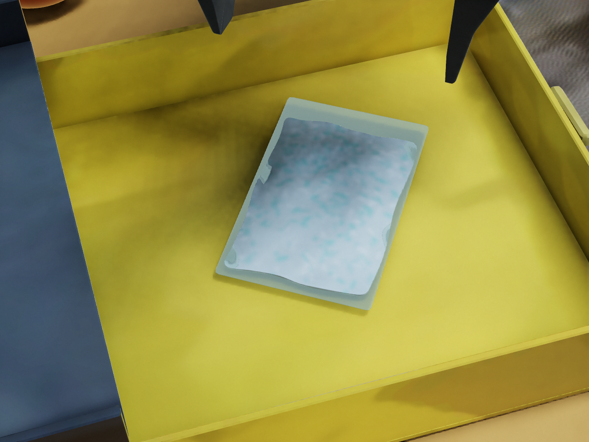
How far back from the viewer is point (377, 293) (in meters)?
0.491

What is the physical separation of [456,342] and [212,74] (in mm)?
170

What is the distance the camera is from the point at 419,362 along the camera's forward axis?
18.53 inches

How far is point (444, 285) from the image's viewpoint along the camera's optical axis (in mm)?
493

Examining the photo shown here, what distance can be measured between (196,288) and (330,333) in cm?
5.9

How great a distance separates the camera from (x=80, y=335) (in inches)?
16.51

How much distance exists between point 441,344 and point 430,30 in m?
0.166

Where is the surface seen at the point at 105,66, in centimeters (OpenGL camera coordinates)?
(-8.3, 6.7, -52.9)

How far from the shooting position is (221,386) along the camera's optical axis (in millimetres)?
466

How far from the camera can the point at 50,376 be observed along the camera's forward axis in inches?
16.14

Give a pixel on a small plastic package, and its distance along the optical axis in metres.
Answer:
[349, 200], 0.508 metres

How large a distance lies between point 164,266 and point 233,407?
73mm

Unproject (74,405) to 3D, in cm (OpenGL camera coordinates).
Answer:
(-7.4, -6.2, -40.3)

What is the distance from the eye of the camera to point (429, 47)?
576 millimetres

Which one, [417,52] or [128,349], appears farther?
[417,52]

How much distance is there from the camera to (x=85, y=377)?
409 millimetres

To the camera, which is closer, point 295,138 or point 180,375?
point 180,375

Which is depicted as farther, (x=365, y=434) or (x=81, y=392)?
(x=365, y=434)
